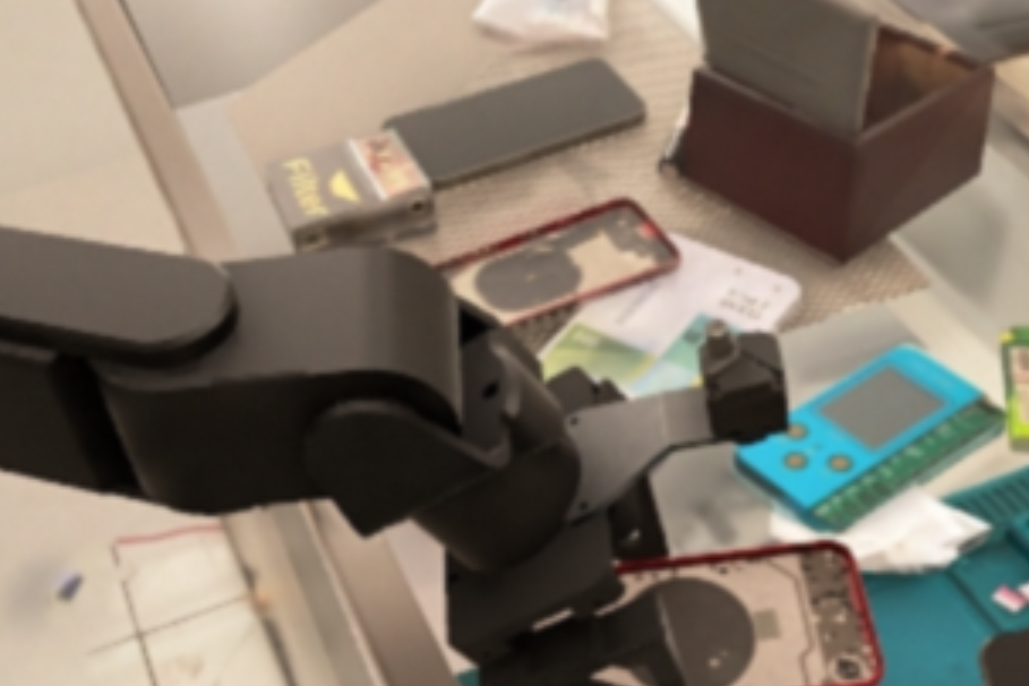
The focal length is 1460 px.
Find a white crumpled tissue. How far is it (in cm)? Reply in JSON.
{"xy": [908, 521], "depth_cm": 64.9}
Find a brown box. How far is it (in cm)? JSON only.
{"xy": [820, 93], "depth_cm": 73.9}
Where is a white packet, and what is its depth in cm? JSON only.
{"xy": [562, 8], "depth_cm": 99.1}
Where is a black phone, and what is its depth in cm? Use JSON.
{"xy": [575, 93], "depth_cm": 91.5}
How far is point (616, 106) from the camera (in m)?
0.899
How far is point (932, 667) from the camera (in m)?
0.605
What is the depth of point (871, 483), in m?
0.669
